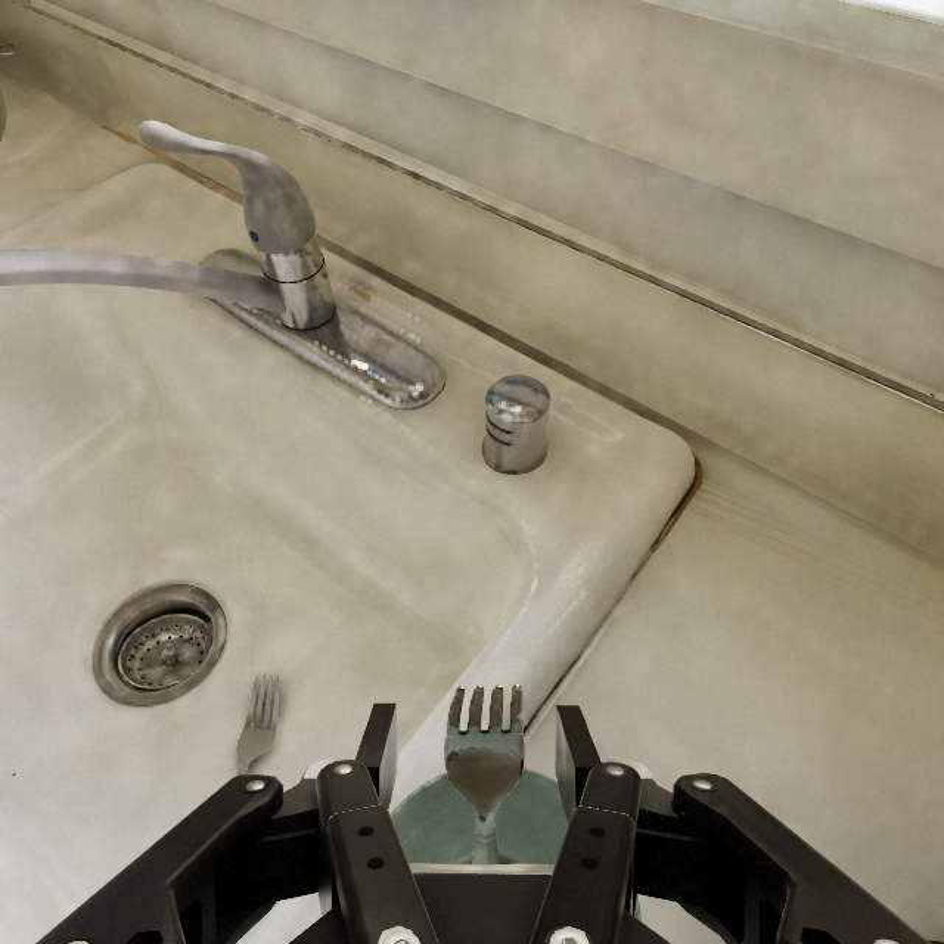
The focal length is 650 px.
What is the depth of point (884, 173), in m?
0.303
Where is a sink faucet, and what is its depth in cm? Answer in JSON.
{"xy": [393, 373], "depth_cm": 47.3}
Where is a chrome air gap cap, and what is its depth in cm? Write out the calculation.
Location: (514, 404)
Endpoints: (514, 474), (518, 374)
Size in the image = sqrt((518 - 514)^2 + (474 - 374)^2) = 100 px
Real size ≈ 6.7 cm
Distance from the camera = focal length * real size / size in the image = 650 * 6.7 / 100 = 43.5 cm
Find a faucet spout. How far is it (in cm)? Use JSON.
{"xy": [73, 272], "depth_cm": 36.8}
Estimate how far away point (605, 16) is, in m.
0.334
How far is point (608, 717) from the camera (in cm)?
35.3
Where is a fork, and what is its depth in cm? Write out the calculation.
Location: (471, 766)
Endpoints: (447, 775), (521, 775)
Size in the image = 521 - 447 = 74 px
Real size ≈ 2.5 cm
Distance from the camera = focal length * real size / size in the image = 650 * 2.5 / 74 = 22.0 cm
